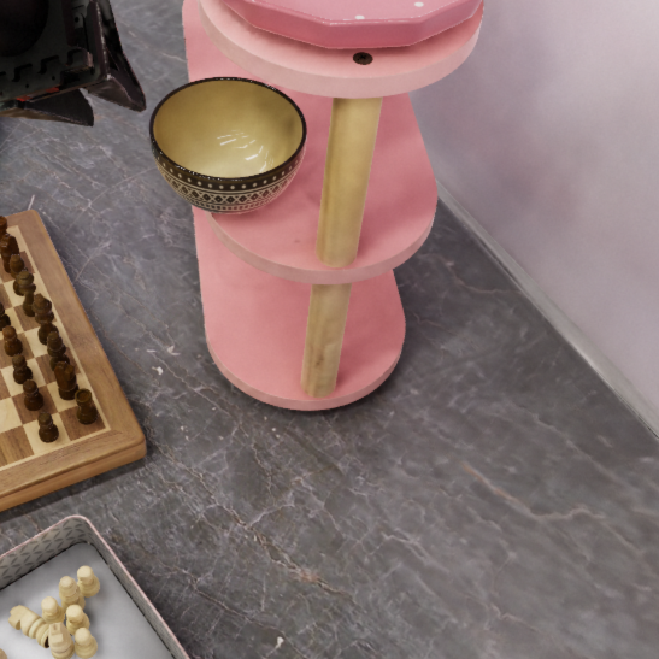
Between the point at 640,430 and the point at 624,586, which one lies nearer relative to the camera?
the point at 624,586

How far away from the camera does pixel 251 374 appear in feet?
2.769

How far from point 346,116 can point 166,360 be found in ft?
1.177

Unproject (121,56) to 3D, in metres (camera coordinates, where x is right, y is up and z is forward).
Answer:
(-0.139, 0.182, 0.659)

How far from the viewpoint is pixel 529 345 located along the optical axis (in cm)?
92.4

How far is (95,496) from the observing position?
31.21 inches

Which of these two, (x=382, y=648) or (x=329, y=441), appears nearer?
(x=382, y=648)

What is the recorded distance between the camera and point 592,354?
36.95 inches

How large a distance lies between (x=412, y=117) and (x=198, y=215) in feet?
0.819

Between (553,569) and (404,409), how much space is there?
18.5 centimetres

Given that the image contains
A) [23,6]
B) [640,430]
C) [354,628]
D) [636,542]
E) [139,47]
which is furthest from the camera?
[139,47]

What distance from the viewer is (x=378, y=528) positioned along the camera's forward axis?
0.795 meters

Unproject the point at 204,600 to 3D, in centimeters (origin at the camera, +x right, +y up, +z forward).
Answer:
(-9.5, -20.5, 74.6)

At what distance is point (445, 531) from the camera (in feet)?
2.616

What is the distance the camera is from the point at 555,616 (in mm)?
760

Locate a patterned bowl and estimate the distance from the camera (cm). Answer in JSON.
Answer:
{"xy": [190, 142], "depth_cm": 74.5}

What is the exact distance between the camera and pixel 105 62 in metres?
0.606

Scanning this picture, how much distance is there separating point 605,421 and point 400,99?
1.090 feet
